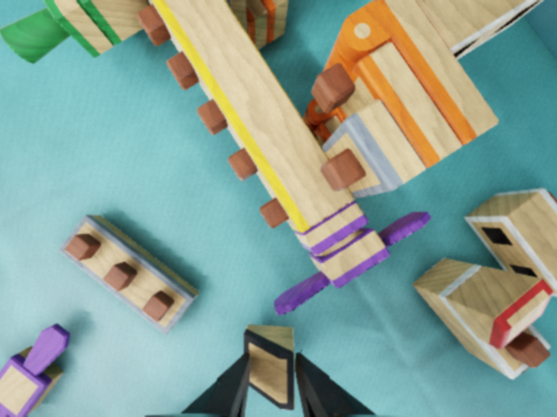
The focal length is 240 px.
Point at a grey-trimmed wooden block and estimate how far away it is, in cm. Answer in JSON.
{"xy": [135, 282], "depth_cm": 16.6}
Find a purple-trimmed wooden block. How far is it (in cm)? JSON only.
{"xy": [16, 386], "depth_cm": 16.3}
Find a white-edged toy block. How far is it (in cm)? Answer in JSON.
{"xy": [533, 346], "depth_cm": 13.5}
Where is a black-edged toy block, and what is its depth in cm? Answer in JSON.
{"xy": [280, 364], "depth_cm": 13.3}
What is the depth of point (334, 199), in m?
0.119
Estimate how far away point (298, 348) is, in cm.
17.9
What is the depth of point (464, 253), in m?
0.181
